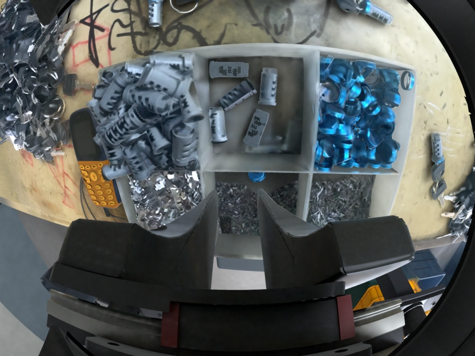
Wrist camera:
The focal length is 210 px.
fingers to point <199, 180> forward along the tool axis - 2.1 centimeters.
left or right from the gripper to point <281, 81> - Right.
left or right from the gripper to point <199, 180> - Left.
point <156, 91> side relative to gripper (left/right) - Left.
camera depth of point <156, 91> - 11.6 centimeters.
